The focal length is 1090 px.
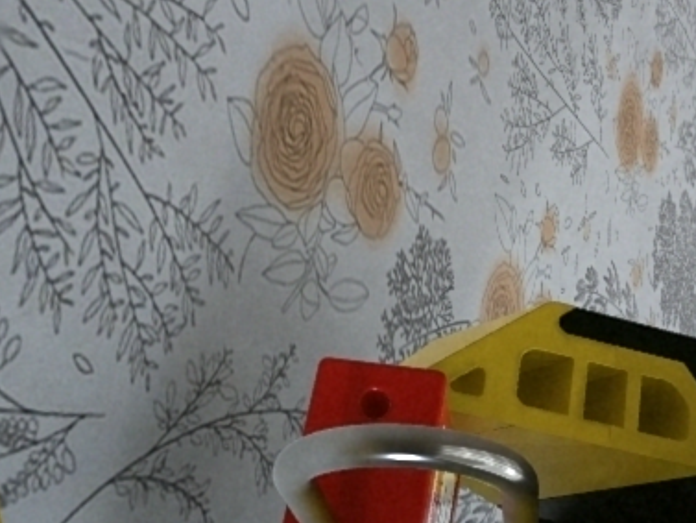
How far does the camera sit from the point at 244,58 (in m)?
0.240

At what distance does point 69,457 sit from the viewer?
0.202 m

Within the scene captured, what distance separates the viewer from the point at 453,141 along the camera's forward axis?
0.338 meters

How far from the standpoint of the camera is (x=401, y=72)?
0.305 metres

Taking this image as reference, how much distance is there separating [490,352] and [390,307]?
4.67 inches

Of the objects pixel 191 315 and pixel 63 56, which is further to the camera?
pixel 191 315

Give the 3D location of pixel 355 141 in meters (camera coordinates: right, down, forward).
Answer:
(0.002, -0.031, 0.285)

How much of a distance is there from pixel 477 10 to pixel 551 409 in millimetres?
187

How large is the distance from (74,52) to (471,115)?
6.97 inches

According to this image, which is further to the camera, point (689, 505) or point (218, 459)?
point (218, 459)

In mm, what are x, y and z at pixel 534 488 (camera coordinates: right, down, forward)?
(20, 24, 115)

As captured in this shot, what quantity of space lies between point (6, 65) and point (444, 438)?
11.1 centimetres

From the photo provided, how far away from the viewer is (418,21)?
1.023ft

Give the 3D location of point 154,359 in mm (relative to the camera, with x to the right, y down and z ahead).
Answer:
(-38, 19, 221)

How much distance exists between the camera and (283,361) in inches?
10.31

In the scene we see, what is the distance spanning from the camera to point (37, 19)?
0.617 ft

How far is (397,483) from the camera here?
16.0 cm

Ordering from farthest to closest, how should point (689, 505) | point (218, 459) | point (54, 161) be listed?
point (218, 459) > point (689, 505) > point (54, 161)

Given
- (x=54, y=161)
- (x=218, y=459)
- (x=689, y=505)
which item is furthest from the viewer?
(x=218, y=459)

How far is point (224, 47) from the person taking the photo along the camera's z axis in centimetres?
23.3

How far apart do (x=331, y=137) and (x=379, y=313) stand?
5.5 centimetres

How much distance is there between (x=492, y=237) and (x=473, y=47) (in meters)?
0.066
